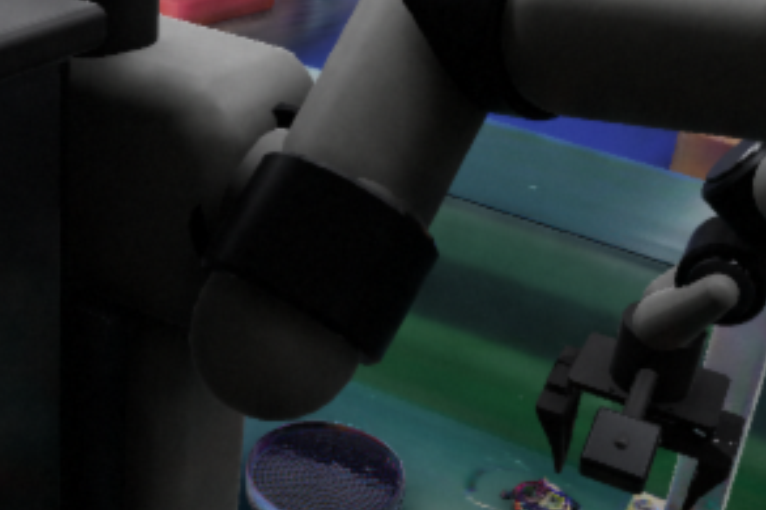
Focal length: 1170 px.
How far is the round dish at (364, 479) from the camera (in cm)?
95.5
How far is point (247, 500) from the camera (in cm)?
94.8
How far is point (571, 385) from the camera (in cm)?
79.2
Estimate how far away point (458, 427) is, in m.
1.074
